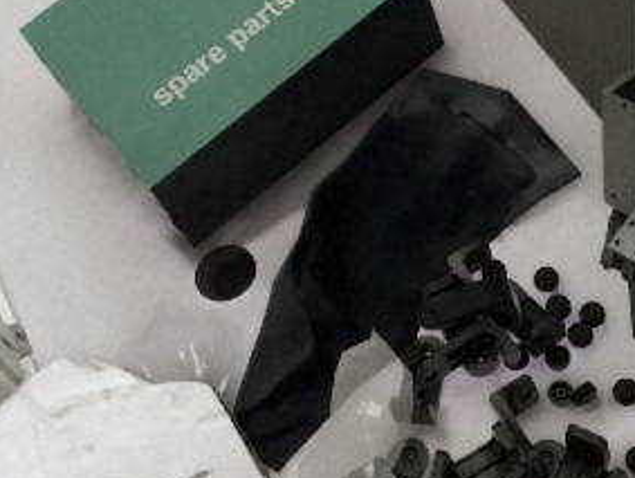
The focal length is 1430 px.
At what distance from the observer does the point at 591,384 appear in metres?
1.192

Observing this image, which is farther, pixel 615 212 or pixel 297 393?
pixel 297 393

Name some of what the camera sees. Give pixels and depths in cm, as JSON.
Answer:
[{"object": "green box", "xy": [245, 149], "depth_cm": 134.1}, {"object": "white package", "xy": [122, 438], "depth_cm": 124.7}]

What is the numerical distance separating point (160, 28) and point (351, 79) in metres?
0.191

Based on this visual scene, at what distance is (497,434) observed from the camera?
1.165m

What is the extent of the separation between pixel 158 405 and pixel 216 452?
0.232 feet

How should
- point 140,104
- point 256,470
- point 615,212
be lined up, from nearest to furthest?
point 615,212, point 256,470, point 140,104

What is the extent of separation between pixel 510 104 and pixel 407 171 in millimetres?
121

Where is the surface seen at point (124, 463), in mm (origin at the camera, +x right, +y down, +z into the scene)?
(-166, 193, 1234)

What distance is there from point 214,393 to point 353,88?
1.090 ft

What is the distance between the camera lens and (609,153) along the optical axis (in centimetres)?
93.8

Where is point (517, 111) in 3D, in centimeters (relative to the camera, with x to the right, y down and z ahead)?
(19.2, -12.3, 136.8)

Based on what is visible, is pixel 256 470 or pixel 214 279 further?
pixel 214 279

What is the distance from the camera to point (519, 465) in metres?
1.146

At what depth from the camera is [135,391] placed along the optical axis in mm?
1272

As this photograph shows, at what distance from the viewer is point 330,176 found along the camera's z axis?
4.544ft

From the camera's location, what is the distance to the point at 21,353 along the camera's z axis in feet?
4.455

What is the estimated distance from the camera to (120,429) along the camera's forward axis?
4.110 feet
